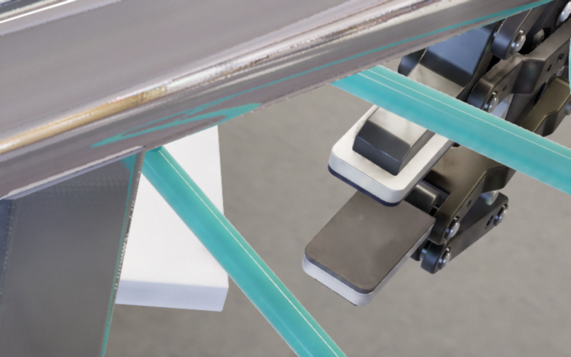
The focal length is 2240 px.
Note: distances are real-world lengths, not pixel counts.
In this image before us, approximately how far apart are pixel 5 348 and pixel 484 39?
28.9 centimetres

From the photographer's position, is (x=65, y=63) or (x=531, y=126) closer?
(x=65, y=63)

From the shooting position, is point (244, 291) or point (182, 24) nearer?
point (182, 24)

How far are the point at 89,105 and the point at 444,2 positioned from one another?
0.06 metres

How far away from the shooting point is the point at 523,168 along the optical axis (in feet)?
1.50

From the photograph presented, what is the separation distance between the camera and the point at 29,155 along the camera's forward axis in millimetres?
283

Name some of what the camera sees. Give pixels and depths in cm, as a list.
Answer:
- green coat hanger [464,121]: 46.9 cm

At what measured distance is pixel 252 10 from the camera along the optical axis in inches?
11.78

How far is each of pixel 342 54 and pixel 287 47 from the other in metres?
0.01

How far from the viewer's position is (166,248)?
1.43 metres

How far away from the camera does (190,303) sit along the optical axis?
1.43 meters

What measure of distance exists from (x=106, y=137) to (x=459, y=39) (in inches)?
11.82

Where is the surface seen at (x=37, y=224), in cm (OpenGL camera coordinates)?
(-3.2, -0.6, -29.3)

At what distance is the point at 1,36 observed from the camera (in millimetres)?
283

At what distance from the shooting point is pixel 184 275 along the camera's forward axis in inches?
55.86

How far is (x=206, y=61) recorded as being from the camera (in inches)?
11.62

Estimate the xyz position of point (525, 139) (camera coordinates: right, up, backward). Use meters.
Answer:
(0.049, 0.008, -0.456)

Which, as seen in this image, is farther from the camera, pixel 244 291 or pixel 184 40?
pixel 244 291
